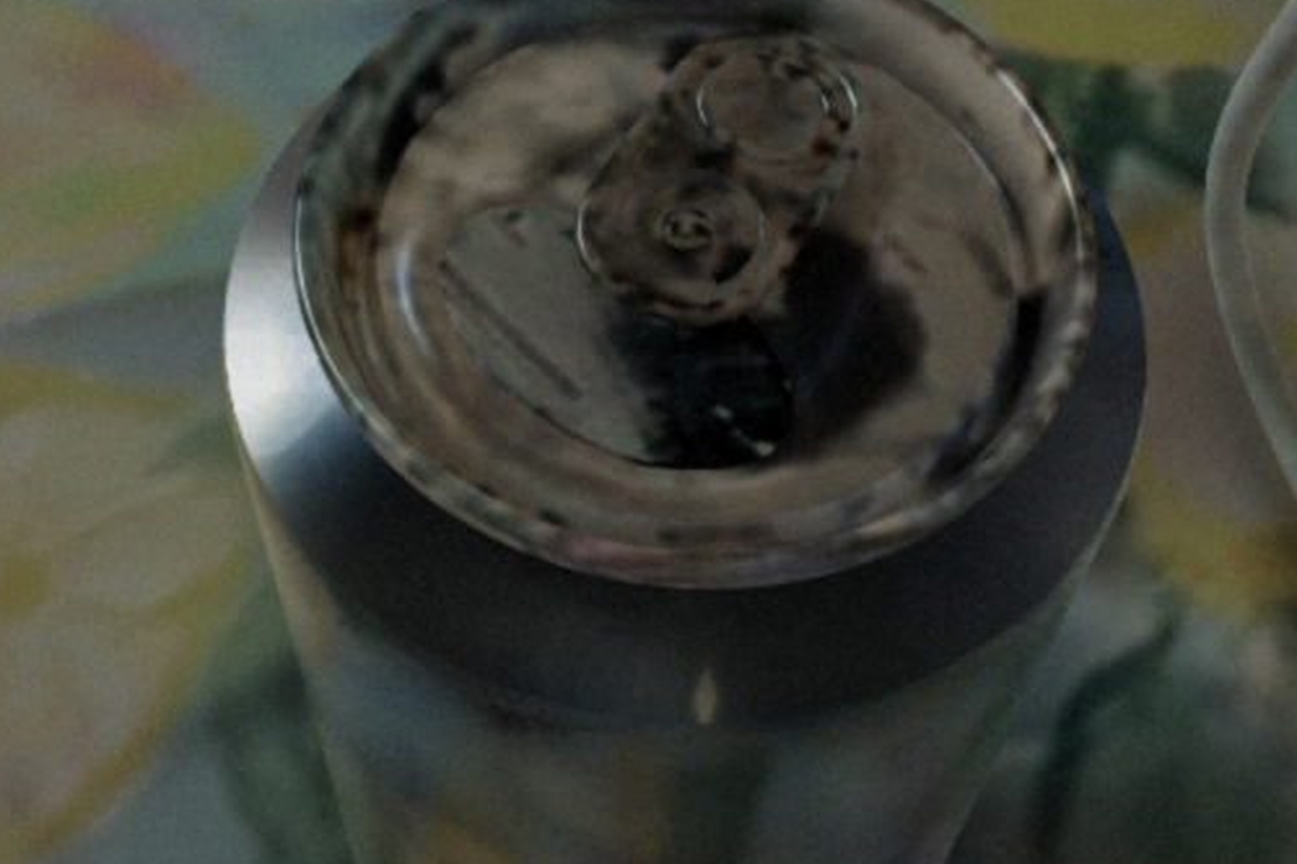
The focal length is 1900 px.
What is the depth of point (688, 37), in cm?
14.0
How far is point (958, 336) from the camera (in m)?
0.127
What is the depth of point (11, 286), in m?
0.268
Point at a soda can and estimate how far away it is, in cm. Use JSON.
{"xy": [680, 582], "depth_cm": 11.4}
